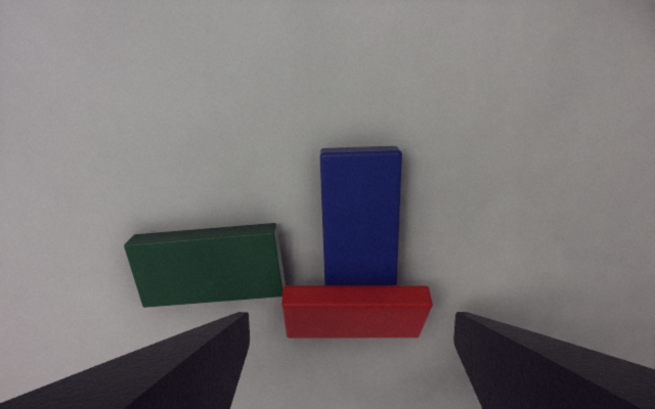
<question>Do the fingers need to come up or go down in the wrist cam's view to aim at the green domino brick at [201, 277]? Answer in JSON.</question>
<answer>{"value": "up"}</answer>
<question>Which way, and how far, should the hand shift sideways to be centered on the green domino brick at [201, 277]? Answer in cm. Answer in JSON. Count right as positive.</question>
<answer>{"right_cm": -4.3}</answer>
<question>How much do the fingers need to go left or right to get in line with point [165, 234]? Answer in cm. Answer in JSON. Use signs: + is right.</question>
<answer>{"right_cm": -5.3}</answer>
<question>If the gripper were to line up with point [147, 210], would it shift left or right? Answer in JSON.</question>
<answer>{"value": "left"}</answer>
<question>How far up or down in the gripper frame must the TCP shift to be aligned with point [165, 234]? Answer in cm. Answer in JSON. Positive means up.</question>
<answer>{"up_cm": 2.4}</answer>
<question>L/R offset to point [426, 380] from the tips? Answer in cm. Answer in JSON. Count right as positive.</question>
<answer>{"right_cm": 2.8}</answer>
